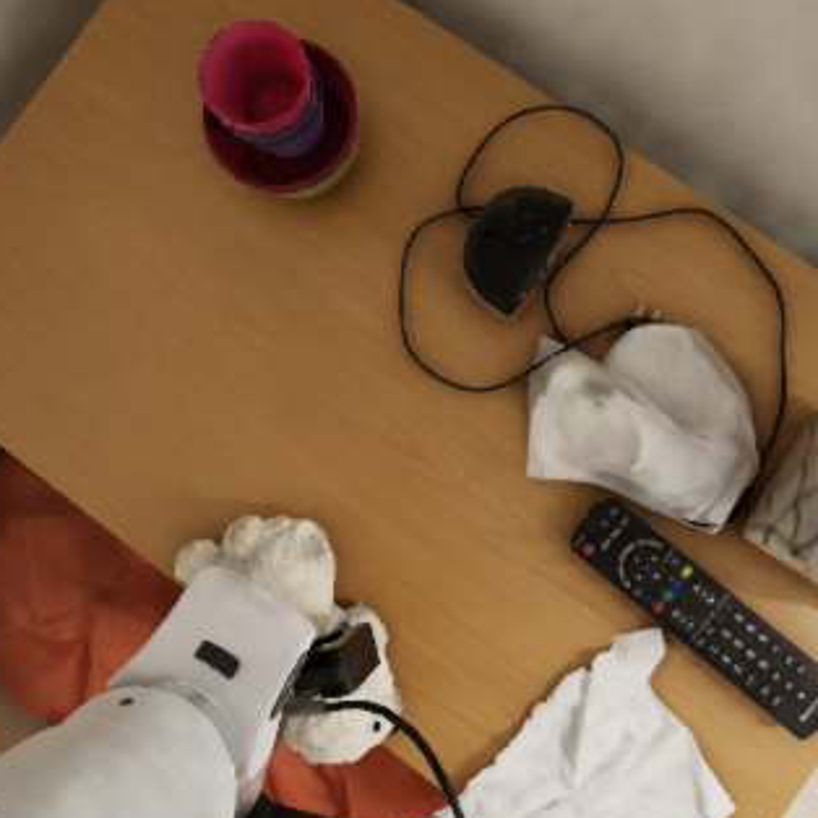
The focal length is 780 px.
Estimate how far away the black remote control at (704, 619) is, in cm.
54.7
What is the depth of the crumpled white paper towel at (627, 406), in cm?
56.4
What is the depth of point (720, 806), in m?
0.559
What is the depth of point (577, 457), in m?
0.570
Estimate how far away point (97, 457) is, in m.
0.626
